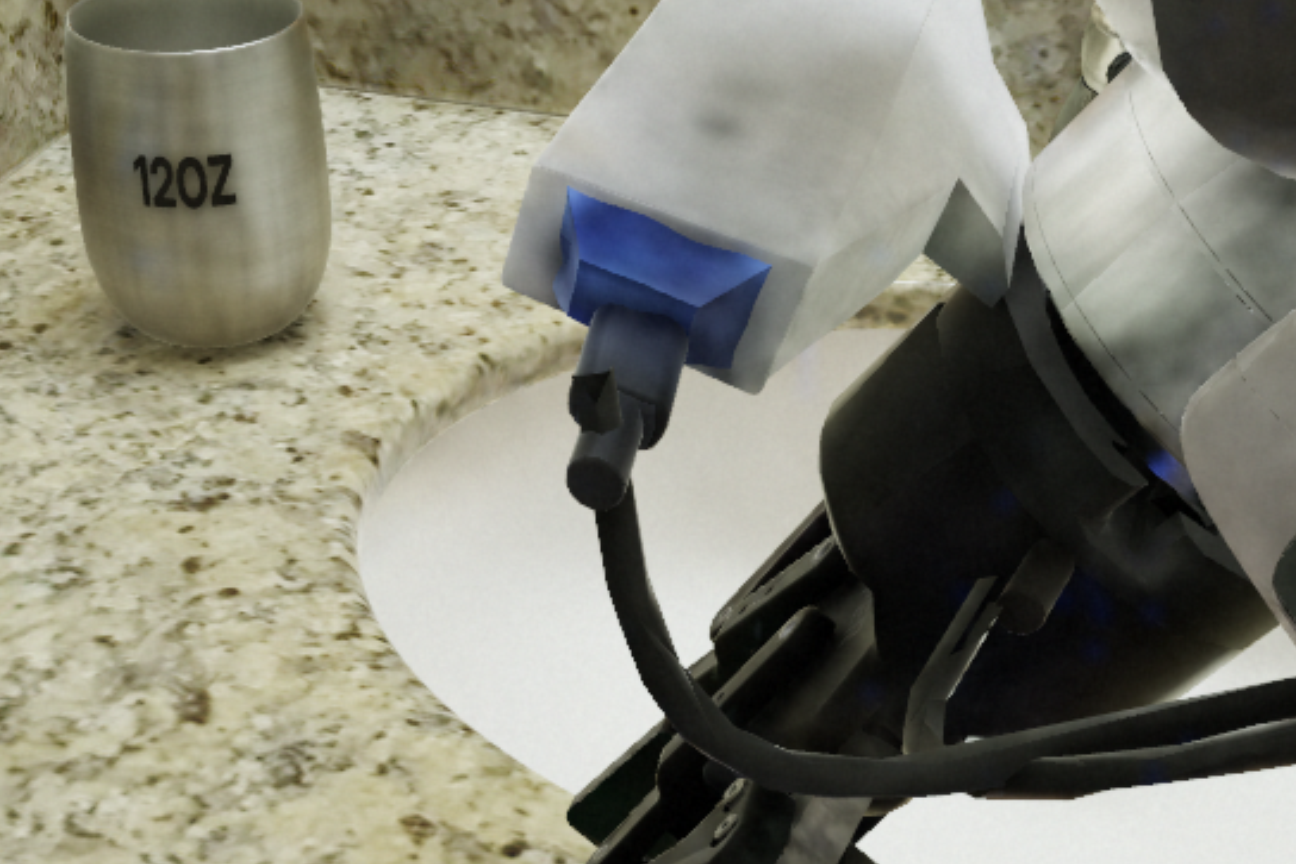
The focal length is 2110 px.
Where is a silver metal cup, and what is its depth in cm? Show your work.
Location: (163, 248)
Edges: (74, 175), (326, 147)
Apparent size = √((326 − 74)² + (175 − 147)²) = 254 px
Real size ≈ 8.5 cm
Depth = focal length × real size / apparent size = 2110 × 8.5 / 254 = 70.6 cm
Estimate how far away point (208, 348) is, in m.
0.74
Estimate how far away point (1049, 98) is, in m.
0.85
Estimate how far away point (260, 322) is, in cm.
73.1
